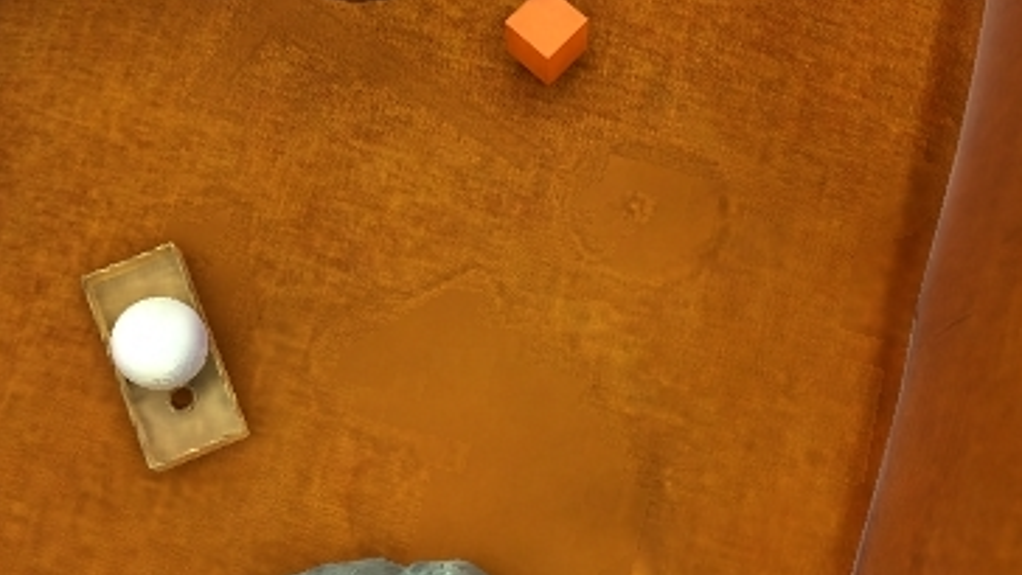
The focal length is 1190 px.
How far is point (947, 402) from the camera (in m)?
0.410
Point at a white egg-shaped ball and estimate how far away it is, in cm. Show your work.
Location: (141, 340)
Edge pixels: (110, 343), (207, 343)
Apparent span = 207 - 110 = 97 px
Actual span ≈ 3.5 cm
Depth = focal length × actual span / apparent span = 1190 × 3.5 / 97 = 42.9 cm
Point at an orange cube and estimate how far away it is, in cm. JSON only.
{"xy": [548, 15], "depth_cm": 50.2}
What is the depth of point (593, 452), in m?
0.484
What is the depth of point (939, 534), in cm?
39.0
